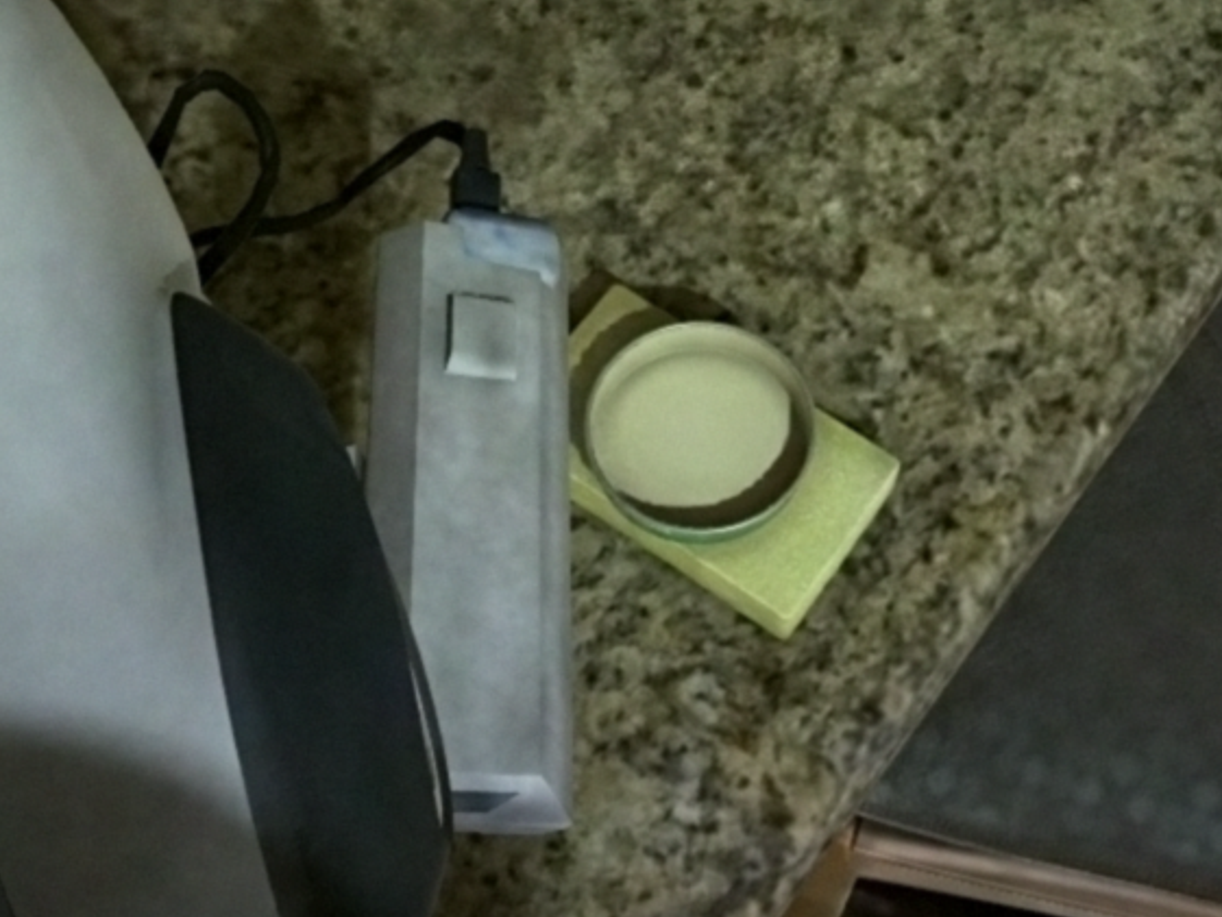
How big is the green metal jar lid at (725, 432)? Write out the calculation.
True size ≈ 7.4 cm
Edge pixels: (584, 432), (816, 432)
Size in the image = 816 − 584 = 232 px
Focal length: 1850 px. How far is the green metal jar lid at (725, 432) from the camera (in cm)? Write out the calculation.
Distance from the camera = focal length × true size / size in the image = 1850 × 7.4 / 232 = 59.0 cm
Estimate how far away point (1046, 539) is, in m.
0.626
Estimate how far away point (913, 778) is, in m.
0.912
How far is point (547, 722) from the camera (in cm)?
37.2
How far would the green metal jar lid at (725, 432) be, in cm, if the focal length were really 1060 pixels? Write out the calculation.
Distance from the camera = focal length × true size / size in the image = 1060 × 7.4 / 232 = 33.8 cm
